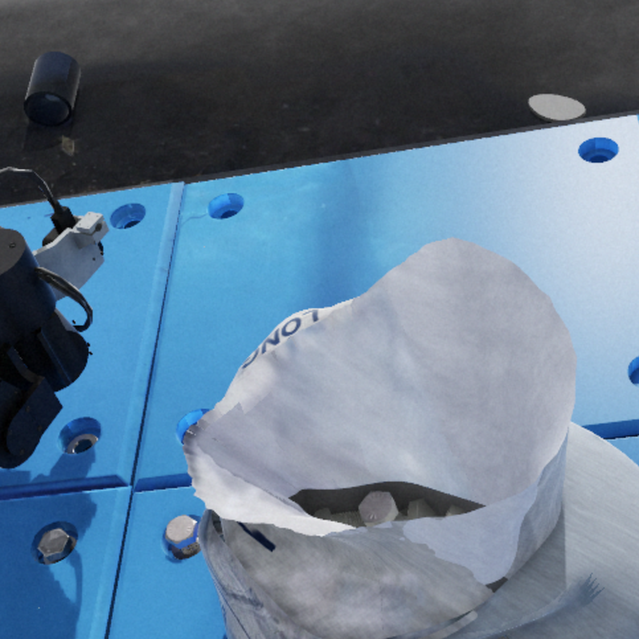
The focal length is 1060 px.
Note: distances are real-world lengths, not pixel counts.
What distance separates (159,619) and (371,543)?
247 mm

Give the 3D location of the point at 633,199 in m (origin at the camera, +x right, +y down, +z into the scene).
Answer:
(0.300, -0.115, 1.002)

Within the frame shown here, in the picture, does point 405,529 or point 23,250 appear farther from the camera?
point 23,250

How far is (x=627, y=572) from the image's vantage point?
26.72 inches

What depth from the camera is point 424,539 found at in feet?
2.054

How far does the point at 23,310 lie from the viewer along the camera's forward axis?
771 millimetres

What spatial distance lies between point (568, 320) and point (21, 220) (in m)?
0.618

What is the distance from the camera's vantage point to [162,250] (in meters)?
1.106

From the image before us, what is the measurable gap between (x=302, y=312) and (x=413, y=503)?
153 millimetres

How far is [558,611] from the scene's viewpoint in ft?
2.193

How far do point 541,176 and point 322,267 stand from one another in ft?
0.783

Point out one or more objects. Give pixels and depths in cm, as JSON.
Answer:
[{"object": "white sack", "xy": [483, 573], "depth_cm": 64.3}]

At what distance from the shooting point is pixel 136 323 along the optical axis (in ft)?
3.409

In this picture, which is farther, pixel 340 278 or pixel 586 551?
pixel 340 278

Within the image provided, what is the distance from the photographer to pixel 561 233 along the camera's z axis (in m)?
0.992

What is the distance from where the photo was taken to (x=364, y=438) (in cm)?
72.2

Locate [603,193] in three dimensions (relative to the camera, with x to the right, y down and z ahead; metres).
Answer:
(0.275, -0.122, 1.015)

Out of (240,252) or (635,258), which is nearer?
(635,258)
